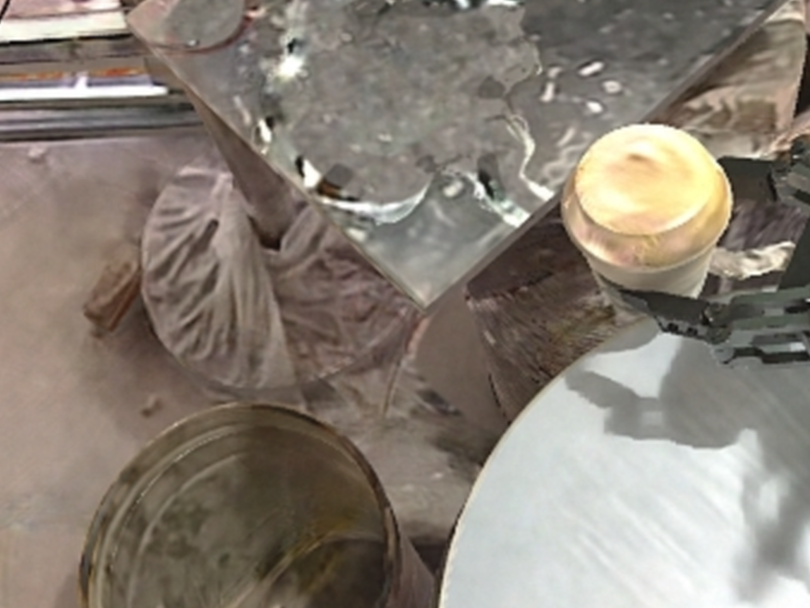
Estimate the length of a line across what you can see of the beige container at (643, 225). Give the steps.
Physical size ≈ 7.9 cm
Opposite edges: (636, 289), (656, 124)
Size in pixels = √((656 - 636)² + (289 - 124)²) = 166 px
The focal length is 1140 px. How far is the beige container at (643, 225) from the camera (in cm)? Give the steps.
Distance = focal length × physical size / size in pixels = 1140 × 7.9 / 166 = 54.3 cm
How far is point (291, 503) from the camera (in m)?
1.323
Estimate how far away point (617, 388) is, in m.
0.636
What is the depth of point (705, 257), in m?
0.550
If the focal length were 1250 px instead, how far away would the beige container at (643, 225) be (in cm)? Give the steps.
Distance = focal length × physical size / size in pixels = 1250 × 7.9 / 166 = 59.5 cm
